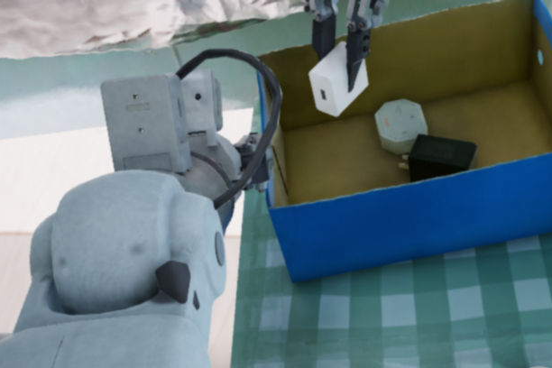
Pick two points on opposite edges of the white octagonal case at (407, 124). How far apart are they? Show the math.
Real size ≈ 5.4 cm
Endpoints: (378, 132), (424, 120)
Apparent size = √((424 - 378)² + (132 - 120)²) = 48 px
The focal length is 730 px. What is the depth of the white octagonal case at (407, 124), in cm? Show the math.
Depth = focal length · real size / apparent size = 730 · 5.4 / 48 = 82.1 cm
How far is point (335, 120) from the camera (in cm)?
88.3
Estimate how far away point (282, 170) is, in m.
0.82
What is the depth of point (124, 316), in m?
0.34
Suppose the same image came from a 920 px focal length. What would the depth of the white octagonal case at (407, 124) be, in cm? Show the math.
Depth = focal length · real size / apparent size = 920 · 5.4 / 48 = 103.5 cm
